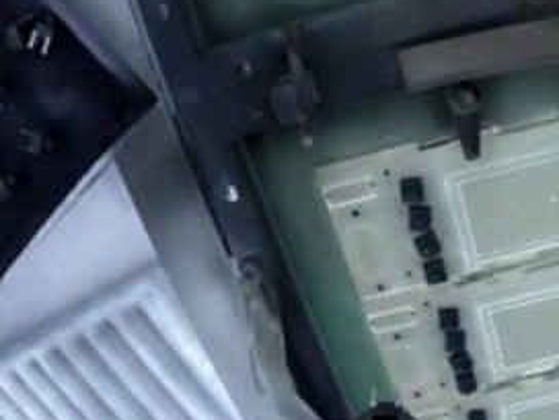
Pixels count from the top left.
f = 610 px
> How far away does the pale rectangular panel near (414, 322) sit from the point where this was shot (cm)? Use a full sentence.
From the viewpoint of this photo, the pale rectangular panel near (414, 322) is 18.3 centimetres away.
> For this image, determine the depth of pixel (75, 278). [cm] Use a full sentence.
Pixel (75, 278) is at a depth of 27.1 centimetres.
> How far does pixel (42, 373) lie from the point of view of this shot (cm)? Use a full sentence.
Measured from the camera, pixel (42, 373) is 29.0 centimetres away.
